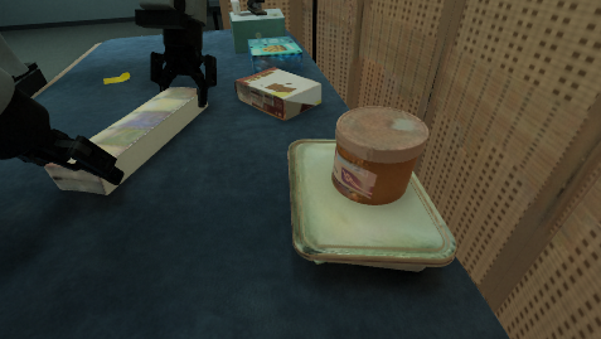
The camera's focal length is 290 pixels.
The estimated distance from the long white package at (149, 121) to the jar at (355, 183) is 38.3 centimetres.
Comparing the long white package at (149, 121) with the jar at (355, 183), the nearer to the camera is the jar.
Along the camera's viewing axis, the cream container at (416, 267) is 30.1 centimetres out.
